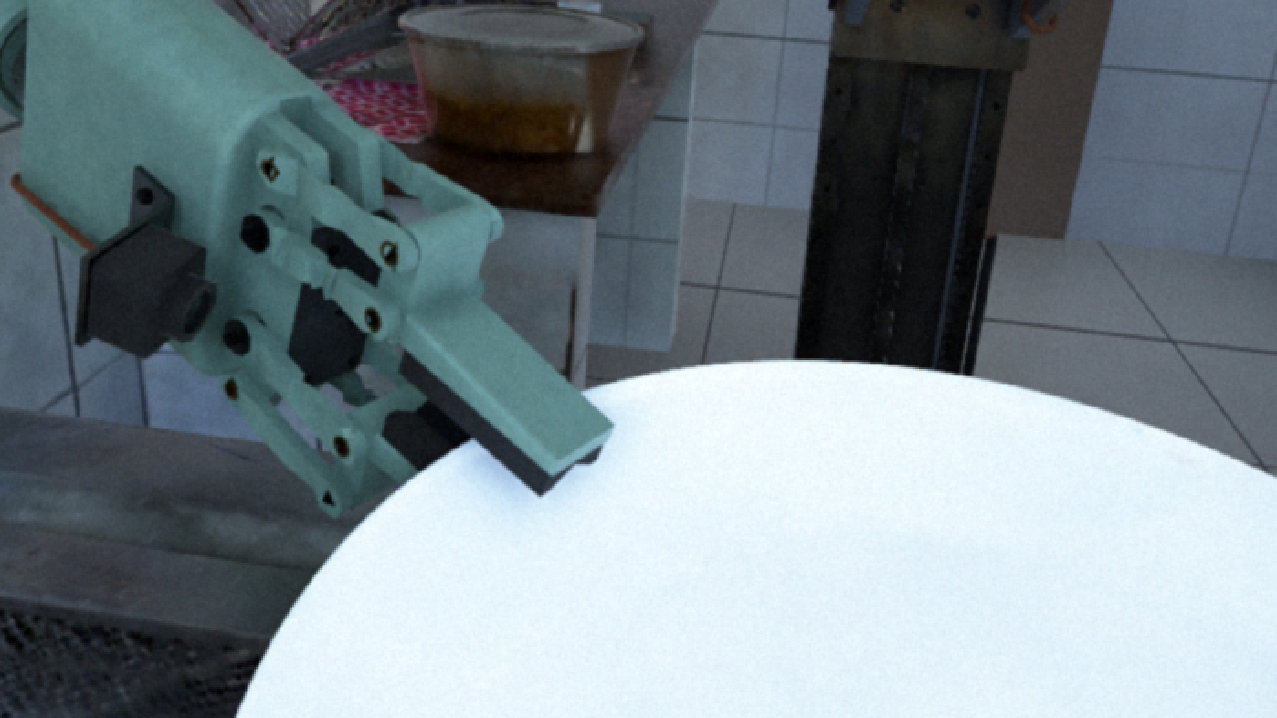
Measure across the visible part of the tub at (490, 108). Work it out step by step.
Actual size ≈ 22.2 cm
Opposite edges: (420, 94), (618, 103)
Size in pixels = √((618 - 420)² + (103 - 94)²) = 198 px
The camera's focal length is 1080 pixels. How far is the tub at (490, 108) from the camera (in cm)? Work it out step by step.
Distance = focal length · actual size / size in pixels = 1080 · 22.2 / 198 = 121.1 cm
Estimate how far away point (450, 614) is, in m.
0.228
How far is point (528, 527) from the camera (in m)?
0.255
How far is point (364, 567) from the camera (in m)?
0.229
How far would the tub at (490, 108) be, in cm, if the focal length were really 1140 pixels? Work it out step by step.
Distance = focal length · actual size / size in pixels = 1140 · 22.2 / 198 = 127.8 cm
